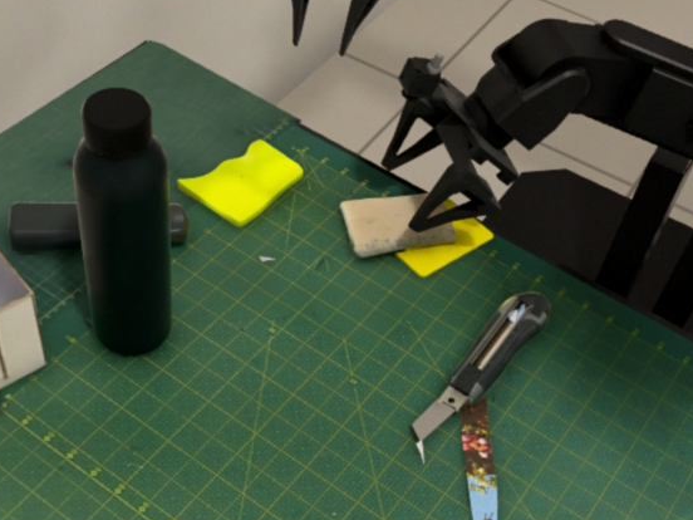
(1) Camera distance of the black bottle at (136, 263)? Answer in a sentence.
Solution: Seen from the camera, the black bottle at (136, 263) lies at a depth of 77.9 centimeters.
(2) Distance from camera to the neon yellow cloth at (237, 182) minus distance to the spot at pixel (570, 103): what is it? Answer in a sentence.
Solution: Relative to the camera, the neon yellow cloth at (237, 182) is deeper than the spot at pixel (570, 103) by 13.4 centimeters.
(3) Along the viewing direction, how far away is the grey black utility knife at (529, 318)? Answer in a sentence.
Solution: The estimated depth of the grey black utility knife at (529, 318) from the camera is 92.0 centimeters.
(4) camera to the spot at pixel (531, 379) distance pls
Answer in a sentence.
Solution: In camera coordinates, the spot at pixel (531, 379) has a depth of 90.2 centimeters.
